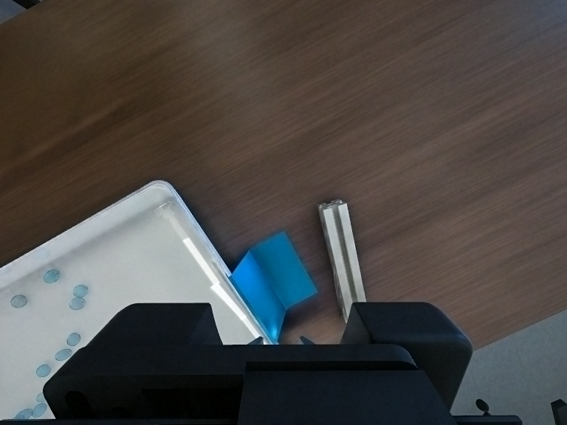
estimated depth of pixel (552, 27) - 16.6 centimeters
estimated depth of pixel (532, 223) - 20.7 centimeters
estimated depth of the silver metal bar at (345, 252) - 18.0 centimeters
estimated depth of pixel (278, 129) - 16.8 centimeters
